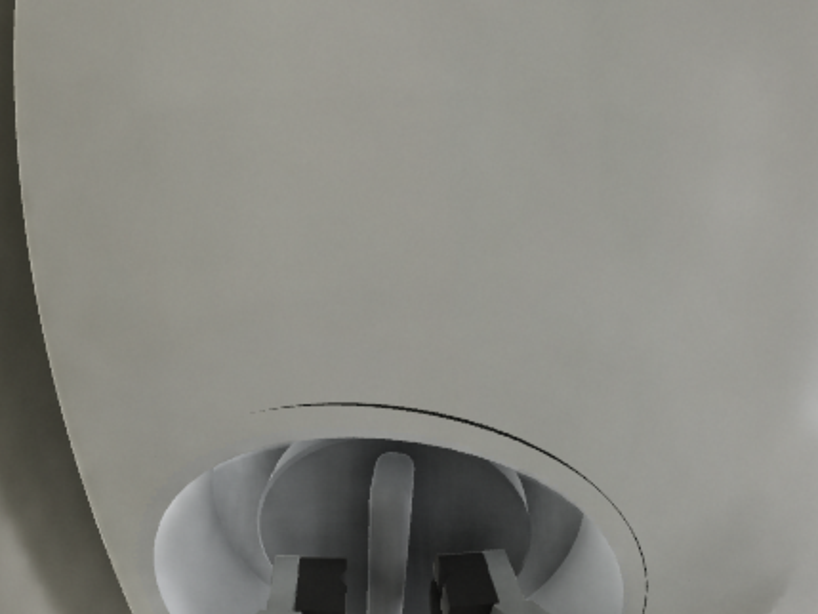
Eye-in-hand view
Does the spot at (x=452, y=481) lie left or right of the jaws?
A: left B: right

B

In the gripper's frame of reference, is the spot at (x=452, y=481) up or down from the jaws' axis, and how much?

2.0 cm up

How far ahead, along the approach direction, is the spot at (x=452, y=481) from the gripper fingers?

0.7 cm

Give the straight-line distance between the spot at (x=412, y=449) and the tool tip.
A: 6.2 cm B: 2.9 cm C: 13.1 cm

B

